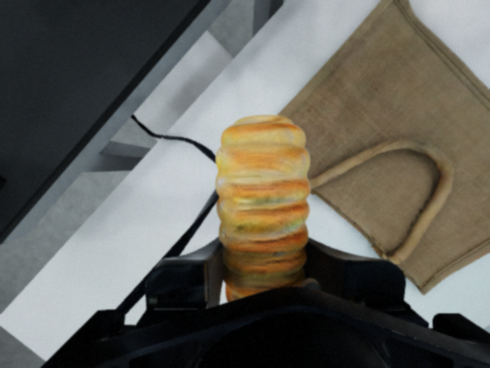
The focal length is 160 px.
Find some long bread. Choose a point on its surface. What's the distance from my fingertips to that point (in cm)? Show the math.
Where the fingertips would meet: at (260, 247), depth: about 13.6 cm
Long bread: at (265, 198), depth: about 9.7 cm
Forward = object depth - fingertip depth = 9.7 - 13.6 = -3.9 cm
Right of the fingertips: about -0.1 cm
Down from the fingertips: about -4.5 cm
Distance = sqrt(forward^2 + right^2 + down^2) = sqrt((-3.9)^2 + (-0.1)^2 + (-4.5)^2) = 6.0 cm
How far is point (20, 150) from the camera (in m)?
0.181
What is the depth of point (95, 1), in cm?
16.3
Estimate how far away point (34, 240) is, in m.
1.065
